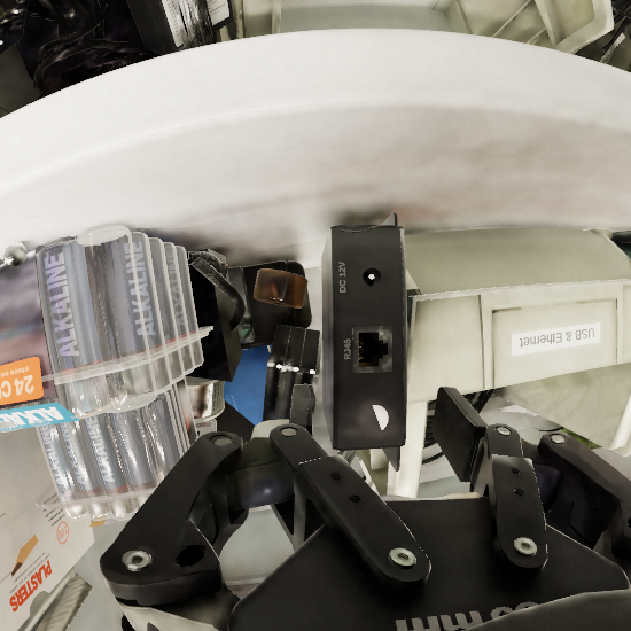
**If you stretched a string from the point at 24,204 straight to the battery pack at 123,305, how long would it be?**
Estimated: 1.6 in.

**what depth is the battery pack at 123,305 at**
Roughly 3.9 in.

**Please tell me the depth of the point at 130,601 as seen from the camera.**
I'd say 2.2 in.

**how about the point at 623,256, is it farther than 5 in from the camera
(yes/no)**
yes

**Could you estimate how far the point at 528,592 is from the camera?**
Its depth is about 2.2 in.

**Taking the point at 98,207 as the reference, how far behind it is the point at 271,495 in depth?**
The gap is 0.9 in.

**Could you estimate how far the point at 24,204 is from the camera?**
About 2.6 in from the camera.

